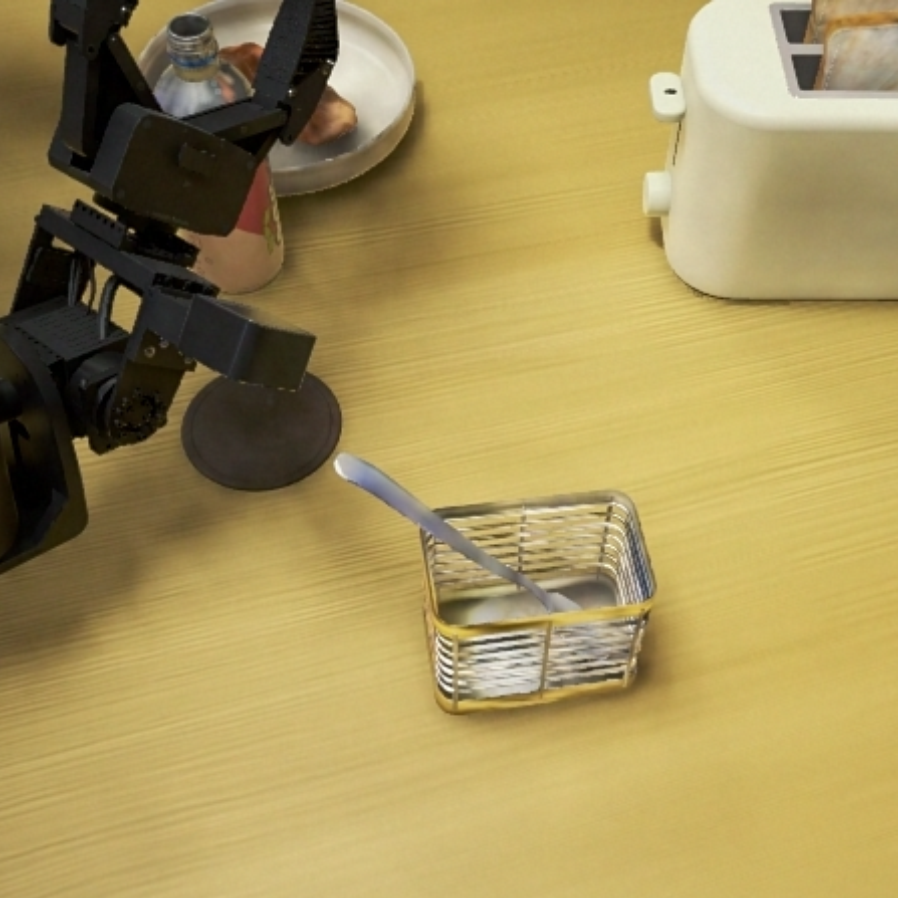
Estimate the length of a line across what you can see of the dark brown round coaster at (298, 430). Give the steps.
Real span ≈ 9.9 cm
Edges: (181, 436), (341, 429)
Span in the image = √((341 − 181)² + (436 − 429)²) = 160 px
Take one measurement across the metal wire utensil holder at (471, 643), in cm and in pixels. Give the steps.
Real span ≈ 12.1 cm
Edges: (424, 614), (656, 588)
Span in the image = √((656 − 424)² + (614 − 588)²) = 233 px
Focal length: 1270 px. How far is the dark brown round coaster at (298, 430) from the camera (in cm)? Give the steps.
Depth = focal length × real span / span in the image = 1270 × 9.9 / 160 = 78.6 cm
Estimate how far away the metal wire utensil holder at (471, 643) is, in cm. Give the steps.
Depth = focal length × real span / span in the image = 1270 × 12.1 / 233 = 66.0 cm
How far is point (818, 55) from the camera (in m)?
0.794
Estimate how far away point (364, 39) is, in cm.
101.4
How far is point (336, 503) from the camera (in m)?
0.778
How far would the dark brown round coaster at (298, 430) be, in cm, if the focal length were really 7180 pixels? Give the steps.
Depth = focal length × real span / span in the image = 7180 × 9.9 / 160 = 444.3 cm
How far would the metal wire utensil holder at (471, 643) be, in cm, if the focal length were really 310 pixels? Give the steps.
Depth = focal length × real span / span in the image = 310 × 12.1 / 233 = 16.1 cm
